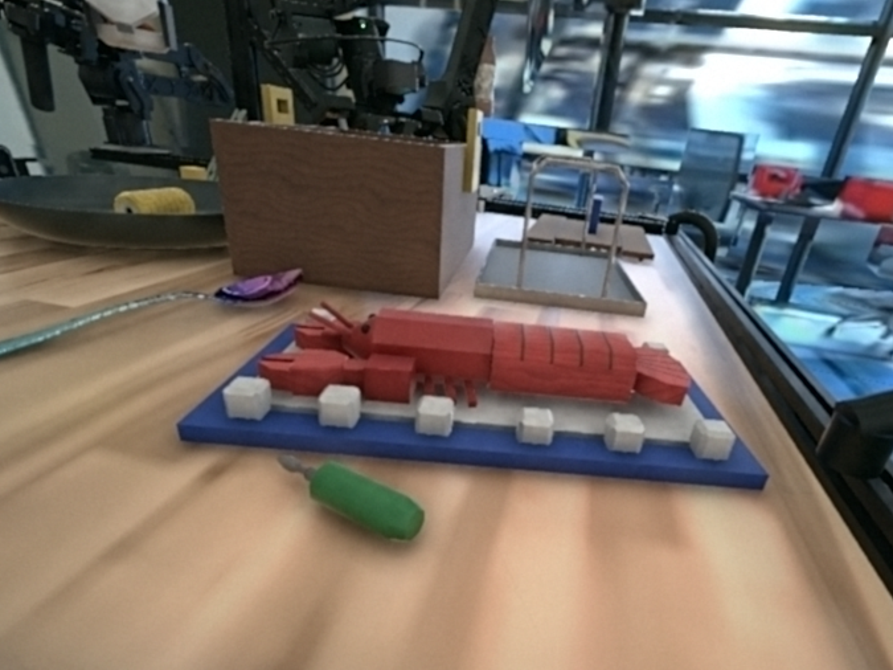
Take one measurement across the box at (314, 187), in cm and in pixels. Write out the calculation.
Real span ≈ 22.9 cm
Endpoints: (218, 176), (476, 207)
Apparent span = sqrt((476 - 218)^2 + (207 - 176)^2) = 260 px
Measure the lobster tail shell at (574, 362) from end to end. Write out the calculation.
Real span ≈ 6.3 cm
Endpoints: (493, 355), (637, 369)
Apparent span = sqrt((637 - 493)^2 + (369 - 355)^2) = 145 px
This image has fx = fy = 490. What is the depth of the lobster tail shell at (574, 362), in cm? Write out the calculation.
Distance = focal length * real span / apparent span = 490 * 6.3 / 145 = 21.3 cm
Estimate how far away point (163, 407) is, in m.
0.211
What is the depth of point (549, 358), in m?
0.214
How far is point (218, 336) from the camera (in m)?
0.281
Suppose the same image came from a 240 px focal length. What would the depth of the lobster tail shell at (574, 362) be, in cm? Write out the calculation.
Distance = focal length * real span / apparent span = 240 * 6.3 / 145 = 10.4 cm
